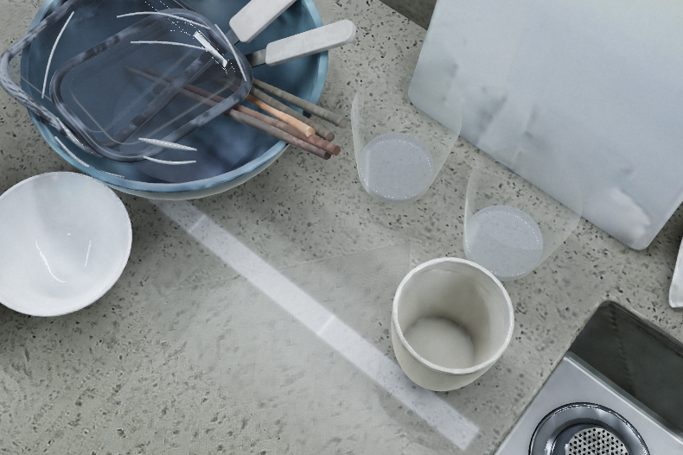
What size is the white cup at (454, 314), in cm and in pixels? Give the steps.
Real size ≈ 9.9 cm
Opposite edges: (402, 367), (493, 276)
Apparent size = √((493 - 402)² + (367 - 276)²) = 129 px
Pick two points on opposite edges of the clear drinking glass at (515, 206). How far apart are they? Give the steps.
Real size ≈ 11.4 cm
Opposite edges: (466, 256), (561, 161)
Apparent size = √((561 - 466)² + (256 - 161)²) = 134 px
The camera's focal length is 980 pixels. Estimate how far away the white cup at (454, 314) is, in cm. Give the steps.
Depth = focal length × real size / apparent size = 980 × 9.9 / 129 = 75.2 cm
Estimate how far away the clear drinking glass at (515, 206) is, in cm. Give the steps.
Depth = focal length × real size / apparent size = 980 × 11.4 / 134 = 83.4 cm
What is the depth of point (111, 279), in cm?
78.0
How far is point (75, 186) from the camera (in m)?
0.827
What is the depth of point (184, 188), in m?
0.757
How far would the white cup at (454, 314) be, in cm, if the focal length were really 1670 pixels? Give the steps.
Depth = focal length × real size / apparent size = 1670 × 9.9 / 129 = 128.2 cm
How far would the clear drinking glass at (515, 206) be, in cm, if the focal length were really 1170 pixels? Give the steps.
Depth = focal length × real size / apparent size = 1170 × 11.4 / 134 = 99.5 cm
